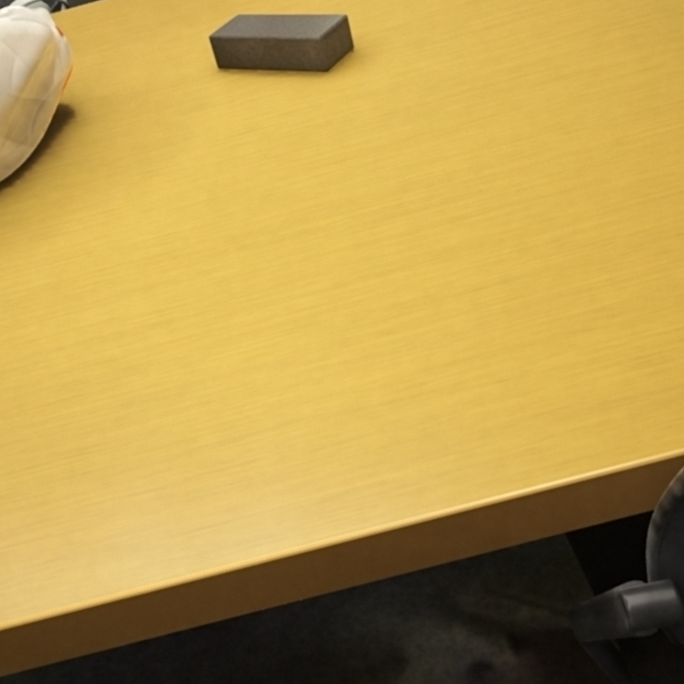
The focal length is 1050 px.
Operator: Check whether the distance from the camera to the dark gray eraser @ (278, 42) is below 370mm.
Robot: No
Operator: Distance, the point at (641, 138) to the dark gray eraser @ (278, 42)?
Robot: 343mm
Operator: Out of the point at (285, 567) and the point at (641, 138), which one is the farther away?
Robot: The point at (641, 138)
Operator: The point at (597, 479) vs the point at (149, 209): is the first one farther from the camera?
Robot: No
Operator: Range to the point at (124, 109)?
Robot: 917mm
